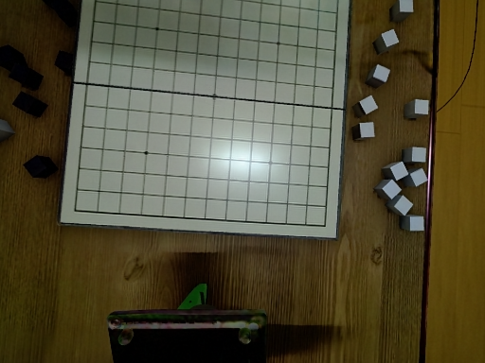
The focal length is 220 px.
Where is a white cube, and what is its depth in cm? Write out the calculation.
Position in the image: (377, 74)
Endpoints: (368, 72), (386, 80)
Size in the image = √((386 − 368)² + (80 − 72)²) = 20 px
Actual size ≈ 1.4 cm
Distance from the camera = focal length × actual size / size in the image = 220 × 1.4 / 20 = 15.4 cm
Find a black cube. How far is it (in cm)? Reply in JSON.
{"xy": [40, 165], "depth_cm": 14.4}
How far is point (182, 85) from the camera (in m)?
0.15
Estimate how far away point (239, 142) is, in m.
0.15
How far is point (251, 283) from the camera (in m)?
0.16
